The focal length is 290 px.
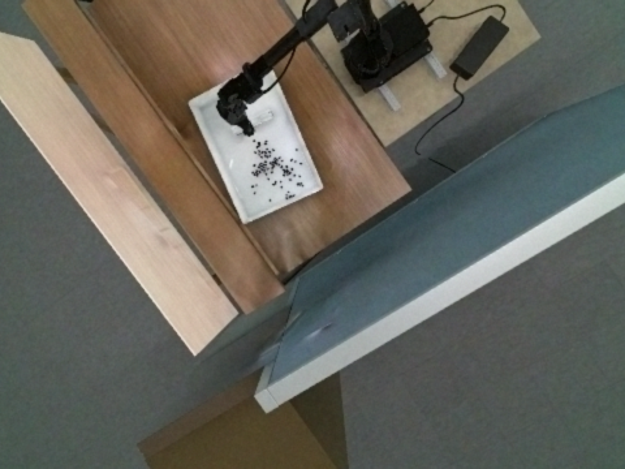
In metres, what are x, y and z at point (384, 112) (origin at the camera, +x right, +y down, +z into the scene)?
(0.201, -0.345, 0.836)

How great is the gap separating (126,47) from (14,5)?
1550 millimetres

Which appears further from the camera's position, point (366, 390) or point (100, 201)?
point (366, 390)

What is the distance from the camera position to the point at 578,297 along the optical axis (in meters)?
1.602

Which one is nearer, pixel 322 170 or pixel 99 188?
pixel 99 188

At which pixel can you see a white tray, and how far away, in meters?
(233, 164), 0.840 meters

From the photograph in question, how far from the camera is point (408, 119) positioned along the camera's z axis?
836mm

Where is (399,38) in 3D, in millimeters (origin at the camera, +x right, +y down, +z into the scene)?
(215, -493, 746)

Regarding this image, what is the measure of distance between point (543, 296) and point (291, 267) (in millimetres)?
1480

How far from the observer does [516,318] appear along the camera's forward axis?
162.5 centimetres

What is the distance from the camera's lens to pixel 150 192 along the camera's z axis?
1614 millimetres

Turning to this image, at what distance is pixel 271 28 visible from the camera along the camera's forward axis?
2.621 feet

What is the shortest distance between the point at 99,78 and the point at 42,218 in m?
1.481

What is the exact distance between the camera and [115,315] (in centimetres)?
170.4

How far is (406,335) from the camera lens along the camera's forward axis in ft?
5.429

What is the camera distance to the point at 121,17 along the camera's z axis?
806 millimetres

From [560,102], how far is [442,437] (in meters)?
1.867

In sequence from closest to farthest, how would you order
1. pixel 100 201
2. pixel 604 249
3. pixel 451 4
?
1. pixel 100 201
2. pixel 451 4
3. pixel 604 249
